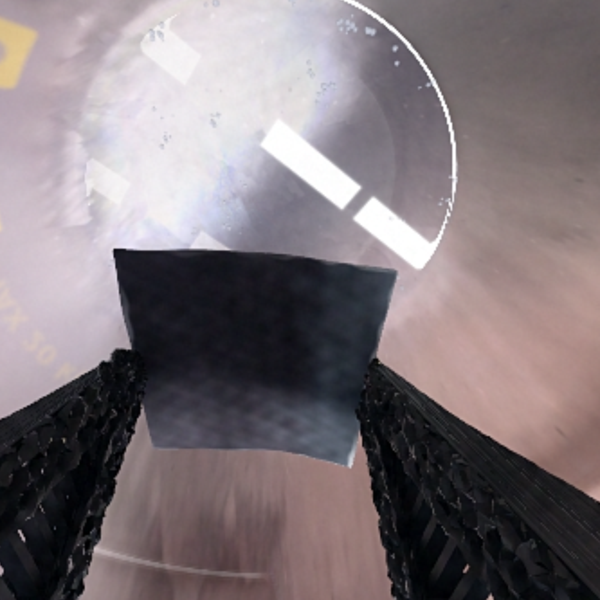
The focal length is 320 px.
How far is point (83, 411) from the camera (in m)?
0.065
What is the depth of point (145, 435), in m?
0.204
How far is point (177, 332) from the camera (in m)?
0.089
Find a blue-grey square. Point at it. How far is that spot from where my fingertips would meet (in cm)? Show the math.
Where the fingertips would meet: at (250, 372), depth ~ 9.6 cm
Blue-grey square: at (289, 323), depth ~ 8.7 cm
Ahead = object depth - fingertip depth = 8.7 - 9.6 = -0.9 cm
Right of the fingertips ~ 1.1 cm
Down from the fingertips ~ -1.6 cm
Straight-line distance = sqrt(ahead**2 + right**2 + down**2) = sqrt((-0.9)**2 + 1.1**2 + (-1.6)**2) = 2.1 cm
